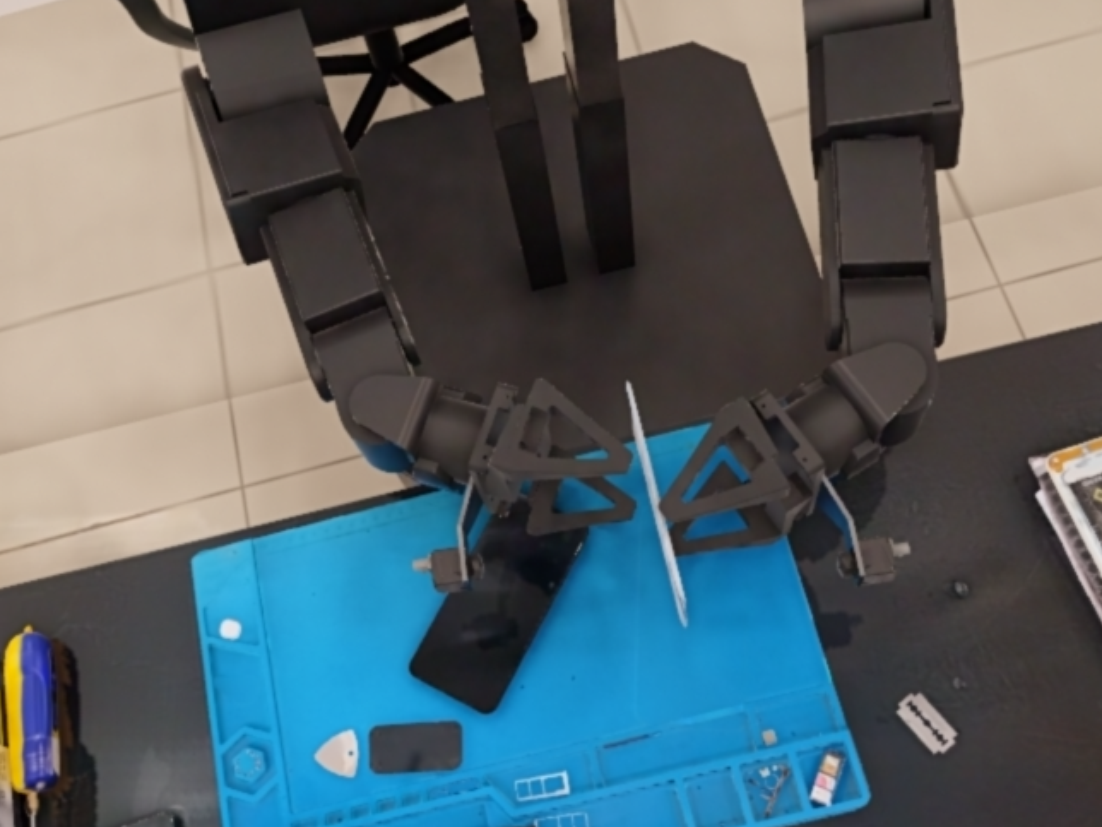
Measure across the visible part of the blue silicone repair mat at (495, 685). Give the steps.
Real span ≈ 45.6 cm
Endpoints: (214, 753), (810, 610)
Span in pixels = sqrt((810 - 214)^2 + (753 - 610)^2) = 613 px
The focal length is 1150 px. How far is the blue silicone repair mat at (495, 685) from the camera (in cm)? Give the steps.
Depth = focal length * real span / span in pixels = 1150 * 45.6 / 613 = 85.5 cm
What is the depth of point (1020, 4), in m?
1.921
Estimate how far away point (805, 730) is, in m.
0.816
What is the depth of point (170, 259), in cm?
194.7
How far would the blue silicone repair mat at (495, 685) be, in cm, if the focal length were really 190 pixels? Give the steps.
Depth = focal length * real span / span in pixels = 190 * 45.6 / 613 = 14.1 cm
